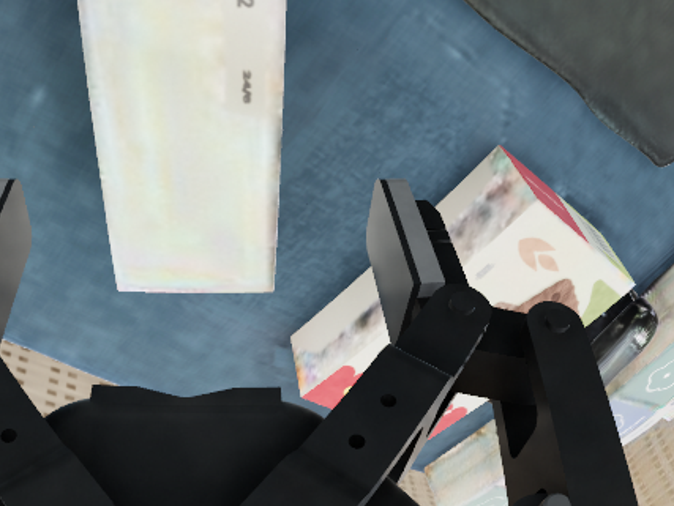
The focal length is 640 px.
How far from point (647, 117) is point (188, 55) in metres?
0.228

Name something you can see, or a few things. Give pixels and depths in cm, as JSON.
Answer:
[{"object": "white box", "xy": [199, 103], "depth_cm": 18.3}]

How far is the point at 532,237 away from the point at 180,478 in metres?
0.216

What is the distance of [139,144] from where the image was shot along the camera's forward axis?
189 mm

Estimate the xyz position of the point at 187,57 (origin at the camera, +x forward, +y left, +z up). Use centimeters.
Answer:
(17.2, 4.2, 5.5)

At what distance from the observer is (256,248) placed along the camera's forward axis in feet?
0.738

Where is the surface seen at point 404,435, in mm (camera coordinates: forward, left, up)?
(93, -11, -27)

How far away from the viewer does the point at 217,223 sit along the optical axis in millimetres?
215

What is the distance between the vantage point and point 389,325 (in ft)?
0.471

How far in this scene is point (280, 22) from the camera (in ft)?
0.557

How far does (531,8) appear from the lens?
0.240 meters

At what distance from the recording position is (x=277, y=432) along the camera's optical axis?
9.8 centimetres

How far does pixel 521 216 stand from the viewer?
10.38 inches
